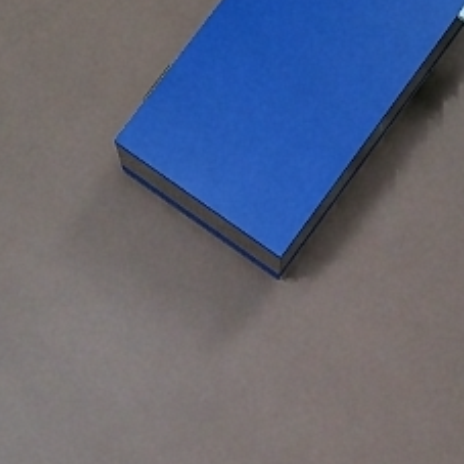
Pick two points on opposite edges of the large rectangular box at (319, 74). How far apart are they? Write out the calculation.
True size ~ 18.7 cm
Edge pixels: (221, 0), (389, 128)
Apparent size = sqrt((389 - 221)**2 + (128 - 0)**2) = 211 px
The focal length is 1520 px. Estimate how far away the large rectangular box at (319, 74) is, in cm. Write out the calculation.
Depth = focal length * true size / apparent size = 1520 * 18.7 / 211 = 134.7 cm
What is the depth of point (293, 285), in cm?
139.7
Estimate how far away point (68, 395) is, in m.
1.369
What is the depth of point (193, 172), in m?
1.304
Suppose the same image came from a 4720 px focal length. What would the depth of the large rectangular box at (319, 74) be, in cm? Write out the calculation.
Depth = focal length * true size / apparent size = 4720 * 18.7 / 211 = 418.3 cm
